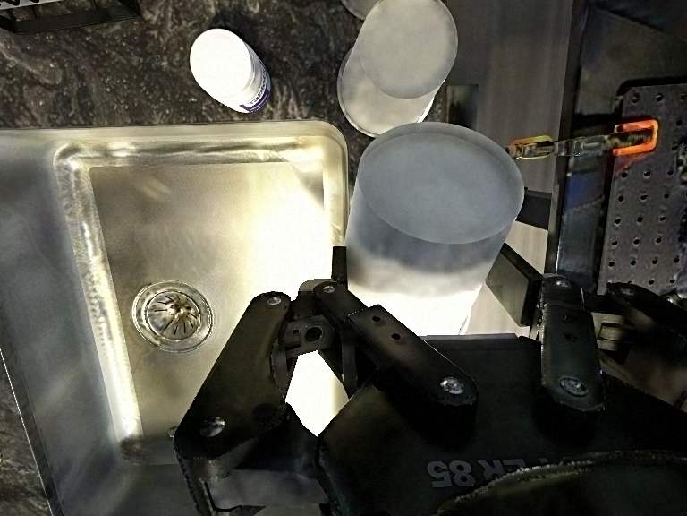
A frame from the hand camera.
Can you tell how far the surface at (331, 121) is from the camera? Use cm. Tell me briefly.
=> Close to 31.6 cm.
If I'm looking through this camera, how far away is the black wire sponge rack at pixel (91, 18)? Use cm. Tell me briefly.
=> Roughly 29.1 cm from the viewpoint.
Give the depth of the sink strainer at pixel (167, 317) relative to the camera. Use cm. Tell me briefly.
=> Around 55.0 cm.
ok so the surface at (286, 148) and the surface at (643, 482), which one is further away from the camera in this shot
Tell me briefly.
=> My answer is the surface at (286, 148).
For the surface at (185, 449) and the surface at (226, 296), whose distance to the camera is larger? Tell me briefly.
=> The surface at (226, 296) is the more distant one.
